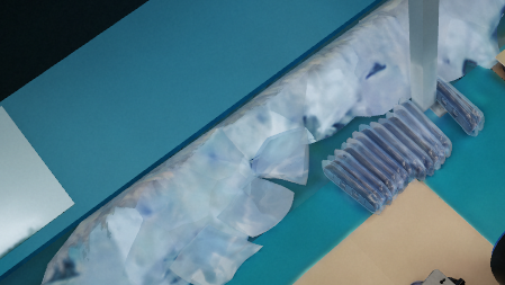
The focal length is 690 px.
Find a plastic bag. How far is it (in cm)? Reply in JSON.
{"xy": [200, 257], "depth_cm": 149.0}
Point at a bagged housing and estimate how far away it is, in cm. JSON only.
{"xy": [405, 151], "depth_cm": 150.6}
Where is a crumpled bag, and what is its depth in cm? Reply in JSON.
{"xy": [245, 130], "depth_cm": 158.8}
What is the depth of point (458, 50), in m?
1.636
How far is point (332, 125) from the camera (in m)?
1.621
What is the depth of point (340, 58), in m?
1.608
